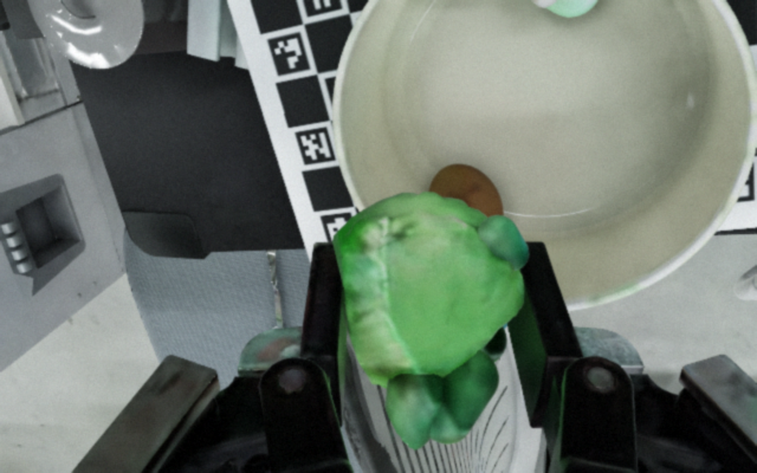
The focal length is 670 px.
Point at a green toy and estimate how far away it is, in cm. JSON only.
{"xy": [428, 338], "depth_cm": 13.8}
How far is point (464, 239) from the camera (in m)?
0.139
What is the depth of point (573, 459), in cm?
10.2
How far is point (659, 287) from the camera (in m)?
1.168
